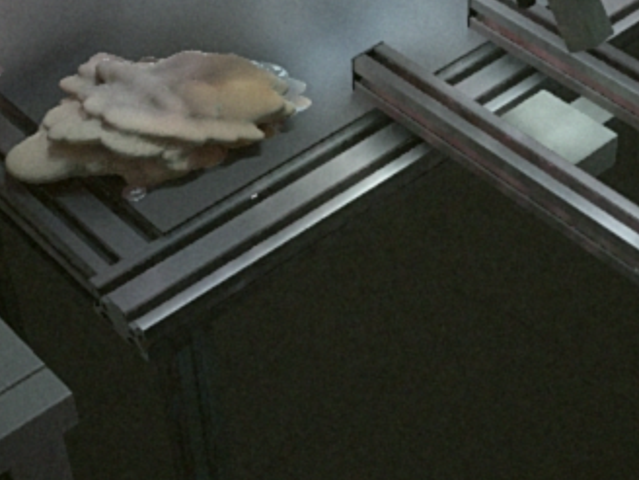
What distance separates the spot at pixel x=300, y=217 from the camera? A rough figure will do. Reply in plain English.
The spot at pixel x=300, y=217 sits about 38 in away.

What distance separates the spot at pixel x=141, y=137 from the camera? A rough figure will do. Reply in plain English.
The spot at pixel x=141, y=137 sits about 38 in away.

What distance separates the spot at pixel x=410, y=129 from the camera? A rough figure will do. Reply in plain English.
The spot at pixel x=410, y=129 sits about 40 in away.

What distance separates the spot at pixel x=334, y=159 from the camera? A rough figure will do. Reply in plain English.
The spot at pixel x=334, y=159 sits about 39 in away.

